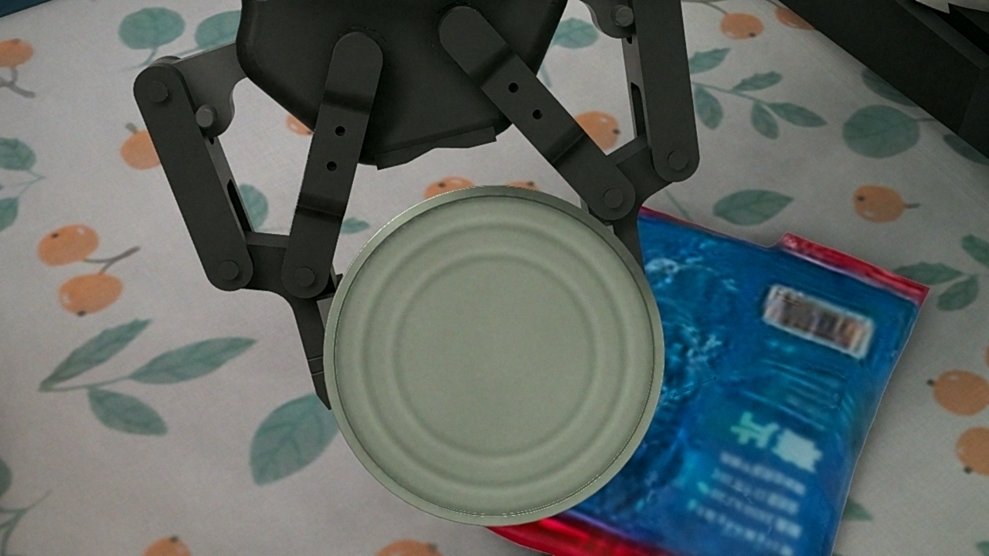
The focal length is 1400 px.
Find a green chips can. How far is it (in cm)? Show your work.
Location: (470, 395)
Endpoints: (323, 355), (664, 355)
Apparent size = 664 - 323 = 341 px
Real size ≈ 6.6 cm
Distance = focal length · real size / apparent size = 1400 · 6.6 / 341 = 27.1 cm
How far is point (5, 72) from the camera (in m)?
0.66
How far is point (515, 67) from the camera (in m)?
0.34
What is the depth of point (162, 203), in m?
0.60
